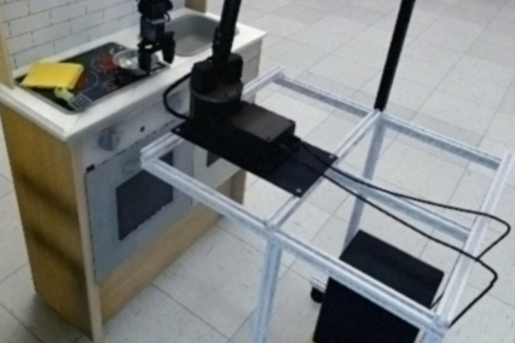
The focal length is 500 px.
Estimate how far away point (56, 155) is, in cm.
99.2
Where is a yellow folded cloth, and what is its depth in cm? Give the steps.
Location: (44, 73)
Edges: (27, 74), (79, 76)
Apparent span = sqrt((79 - 27)^2 + (76 - 74)^2) = 52 px
Real span ≈ 10.3 cm
Distance = focal length * real span / apparent span = 500 * 10.3 / 52 = 99.0 cm
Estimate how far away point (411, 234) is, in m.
1.674
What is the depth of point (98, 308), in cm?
116.4
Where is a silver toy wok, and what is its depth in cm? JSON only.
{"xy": [122, 62], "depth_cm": 109.6}
